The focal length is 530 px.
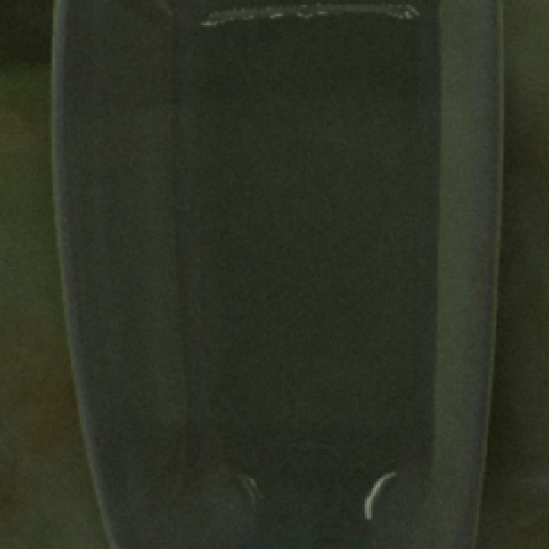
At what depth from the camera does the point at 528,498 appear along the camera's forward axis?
106 mm

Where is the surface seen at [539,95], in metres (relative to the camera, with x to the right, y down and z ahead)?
(0.051, -0.037, 0.093)

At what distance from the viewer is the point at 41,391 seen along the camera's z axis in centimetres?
12.0

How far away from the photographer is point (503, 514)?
10.7cm

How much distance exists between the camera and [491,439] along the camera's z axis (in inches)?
4.14

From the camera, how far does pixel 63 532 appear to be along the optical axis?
127 millimetres

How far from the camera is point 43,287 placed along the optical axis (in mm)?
115

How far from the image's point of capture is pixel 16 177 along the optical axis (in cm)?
11.2

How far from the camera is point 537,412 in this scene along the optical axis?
4.04 inches

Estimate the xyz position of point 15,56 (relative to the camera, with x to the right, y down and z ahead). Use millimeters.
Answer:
(-61, -51, 108)

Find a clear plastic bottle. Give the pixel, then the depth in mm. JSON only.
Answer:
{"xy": [284, 180], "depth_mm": 50}
